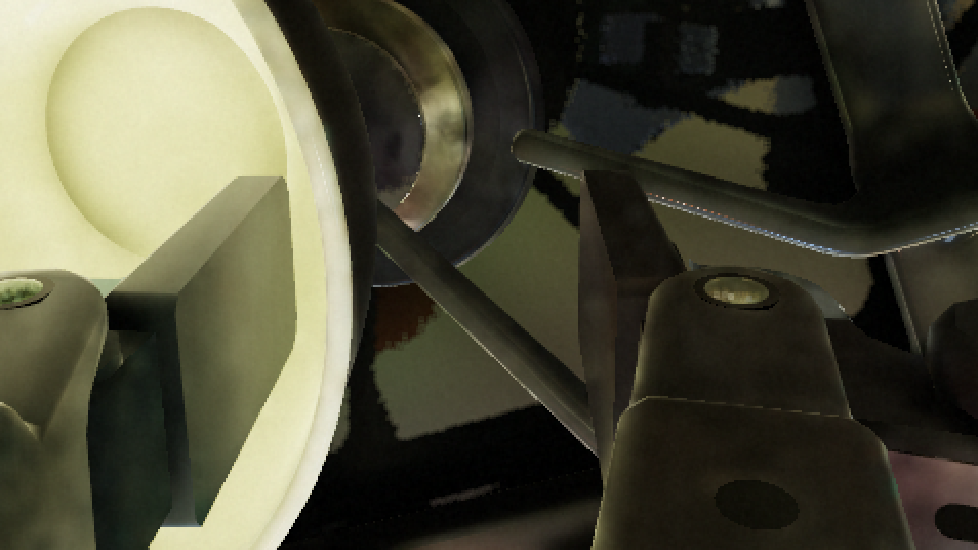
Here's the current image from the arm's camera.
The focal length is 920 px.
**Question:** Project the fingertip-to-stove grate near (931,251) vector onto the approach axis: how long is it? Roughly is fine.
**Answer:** 6 centimeters

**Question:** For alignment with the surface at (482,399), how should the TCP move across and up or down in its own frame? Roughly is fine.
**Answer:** 0 centimeters right, 8 centimeters down

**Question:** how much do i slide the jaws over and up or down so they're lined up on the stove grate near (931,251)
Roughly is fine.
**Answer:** 9 centimeters right, 2 centimeters down

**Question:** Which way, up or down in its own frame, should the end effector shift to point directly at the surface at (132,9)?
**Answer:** up

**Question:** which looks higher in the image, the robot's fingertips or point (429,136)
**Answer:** point (429,136)

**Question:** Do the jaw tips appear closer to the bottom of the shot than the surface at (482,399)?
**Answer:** no

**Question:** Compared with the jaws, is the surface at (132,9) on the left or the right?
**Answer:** left

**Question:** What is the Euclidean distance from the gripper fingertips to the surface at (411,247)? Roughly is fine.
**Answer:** 6 centimeters

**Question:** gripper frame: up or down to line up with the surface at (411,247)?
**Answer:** down

